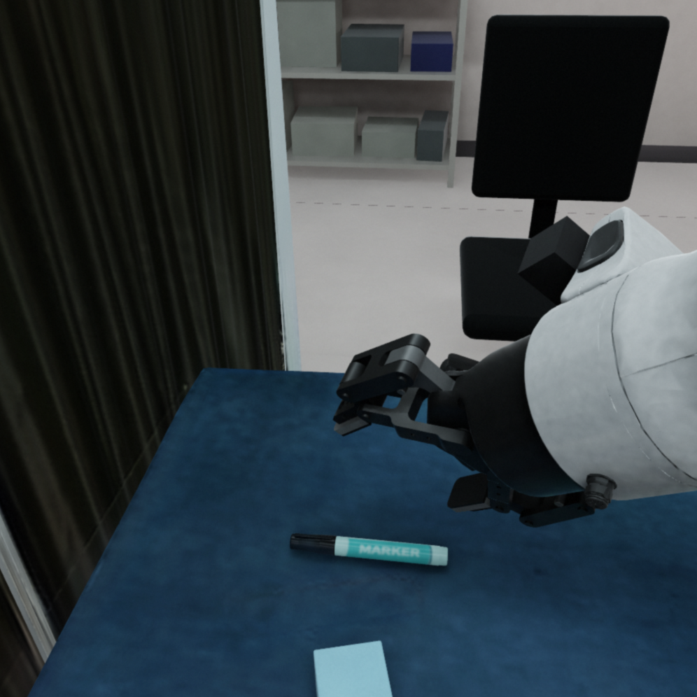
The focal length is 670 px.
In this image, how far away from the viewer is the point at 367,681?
1.517ft

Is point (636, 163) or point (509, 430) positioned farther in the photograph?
point (636, 163)

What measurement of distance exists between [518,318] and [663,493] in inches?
47.20

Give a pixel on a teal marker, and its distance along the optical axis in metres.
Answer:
(420, 553), 0.593 metres

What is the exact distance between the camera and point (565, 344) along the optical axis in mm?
255

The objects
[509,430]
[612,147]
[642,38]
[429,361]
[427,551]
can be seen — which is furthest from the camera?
[612,147]

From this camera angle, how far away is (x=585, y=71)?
60.30 inches

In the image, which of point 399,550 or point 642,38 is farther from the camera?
point 642,38

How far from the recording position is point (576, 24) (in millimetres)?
1482

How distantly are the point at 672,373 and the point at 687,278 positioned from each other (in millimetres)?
32

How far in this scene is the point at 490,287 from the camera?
1.53 m

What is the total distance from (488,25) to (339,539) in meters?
1.32

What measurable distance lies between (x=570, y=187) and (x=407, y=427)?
4.943 ft

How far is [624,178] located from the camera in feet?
5.44

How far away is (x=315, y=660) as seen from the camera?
47.6 cm

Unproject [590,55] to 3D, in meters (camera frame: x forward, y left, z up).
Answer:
(1.512, -0.550, 0.664)

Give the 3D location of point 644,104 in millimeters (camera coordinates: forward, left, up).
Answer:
(1557, -690, 569)

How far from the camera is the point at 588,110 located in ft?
5.18
